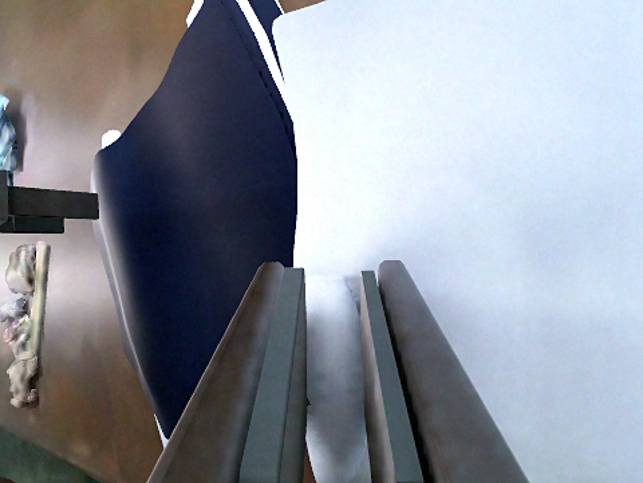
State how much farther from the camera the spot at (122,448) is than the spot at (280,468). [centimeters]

58.8 centimetres

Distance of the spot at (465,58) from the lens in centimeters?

10.9 centimetres

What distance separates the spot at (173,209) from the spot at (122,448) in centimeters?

31.5 centimetres

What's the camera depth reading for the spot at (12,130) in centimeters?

92.7 centimetres

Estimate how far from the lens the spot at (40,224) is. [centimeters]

48.9 centimetres

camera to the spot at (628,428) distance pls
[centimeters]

10.5 centimetres

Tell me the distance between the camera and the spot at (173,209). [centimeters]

53.4 centimetres

